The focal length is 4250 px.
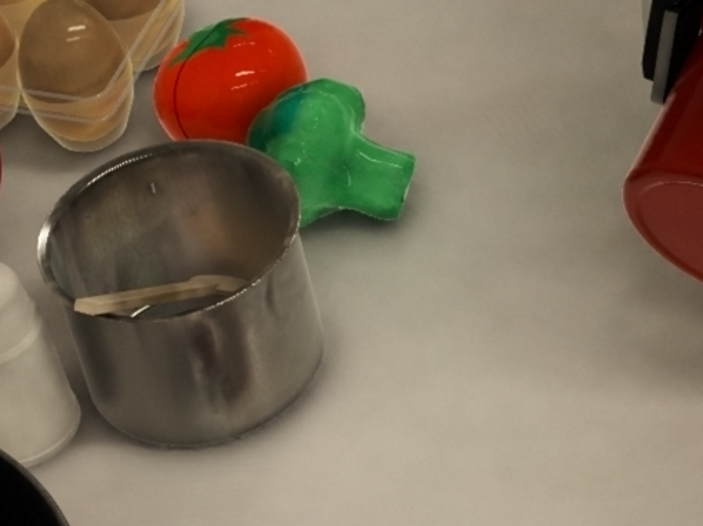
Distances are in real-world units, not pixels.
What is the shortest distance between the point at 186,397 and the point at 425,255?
0.124 m

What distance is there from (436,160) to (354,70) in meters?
0.068

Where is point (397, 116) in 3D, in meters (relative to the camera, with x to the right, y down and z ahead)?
(0.018, -0.057, 1.644)

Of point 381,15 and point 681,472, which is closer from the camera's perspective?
point 681,472

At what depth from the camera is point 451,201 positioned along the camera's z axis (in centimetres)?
160.1

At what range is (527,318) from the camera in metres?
1.546

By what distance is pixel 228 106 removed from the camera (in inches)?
63.25

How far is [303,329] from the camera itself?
1.524m

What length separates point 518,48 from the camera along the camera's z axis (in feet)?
5.449

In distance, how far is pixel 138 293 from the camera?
4.931 feet

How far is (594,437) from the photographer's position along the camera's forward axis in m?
1.494

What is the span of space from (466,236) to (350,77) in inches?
4.39

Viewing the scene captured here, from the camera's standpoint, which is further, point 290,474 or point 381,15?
point 381,15

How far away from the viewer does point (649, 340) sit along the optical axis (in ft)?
5.004

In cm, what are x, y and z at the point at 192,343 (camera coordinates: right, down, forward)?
(-5.6, 2.8, 149.1)

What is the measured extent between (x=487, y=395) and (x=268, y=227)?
4.18 inches
